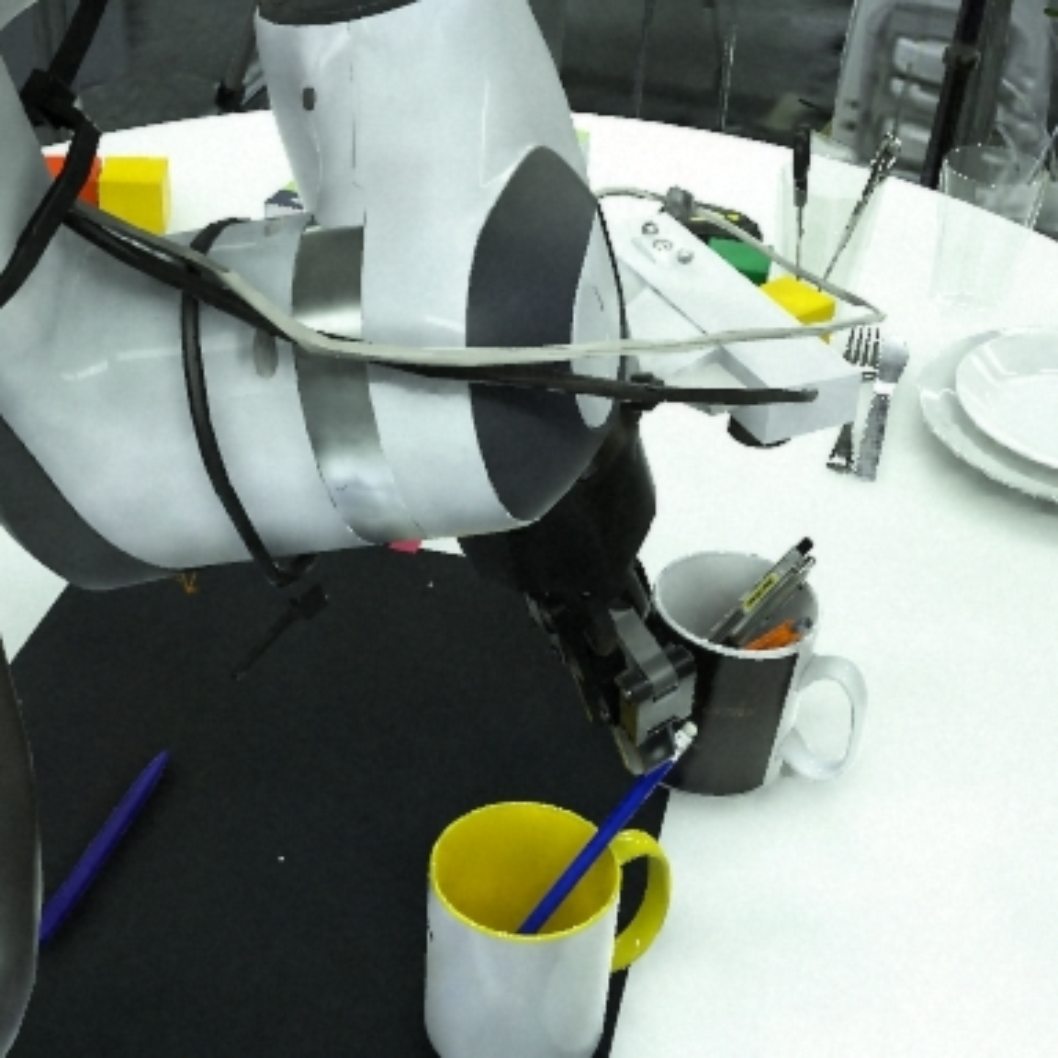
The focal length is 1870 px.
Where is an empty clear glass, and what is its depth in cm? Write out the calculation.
Position in the image: (990, 177)
Opposite edges: (969, 324), (998, 146)
Span in pixels = √((998 - 969)² + (324 - 146)²) = 180 px
True span ≈ 13.7 cm
Distance from the camera = focal length · true span / span in pixels = 1870 · 13.7 / 180 = 142.3 cm
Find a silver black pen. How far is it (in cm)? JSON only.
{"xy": [797, 577], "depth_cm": 96.5}
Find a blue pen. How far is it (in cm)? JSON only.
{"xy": [75, 888], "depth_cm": 88.8}
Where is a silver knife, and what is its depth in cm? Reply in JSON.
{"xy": [891, 373], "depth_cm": 136.8}
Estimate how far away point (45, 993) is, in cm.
84.7
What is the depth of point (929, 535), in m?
1.199
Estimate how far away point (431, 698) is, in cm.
103.4
